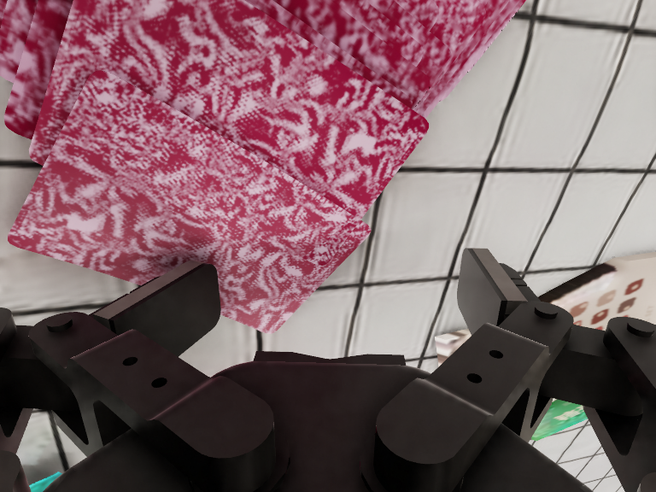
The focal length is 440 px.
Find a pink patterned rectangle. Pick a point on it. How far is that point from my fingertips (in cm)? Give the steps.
Where the fingertips would meet: pixel (334, 263), depth ≈ 15.6 cm
Pink patterned rectangle: pixel (150, 210), depth ≈ 12.3 cm
Ahead = object depth − fingertip depth = 12.3 − 15.6 = -3.3 cm
Right of the fingertips ≈ -5.2 cm
Down from the fingertips ≈ -1.6 cm
Distance = √(ahead² + right² + down²) = √((-3.3)² + (-5.2)² + (-1.6)²) = 6.4 cm
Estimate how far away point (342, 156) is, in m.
0.13
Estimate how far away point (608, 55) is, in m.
0.14
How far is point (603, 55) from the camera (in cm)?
14.1
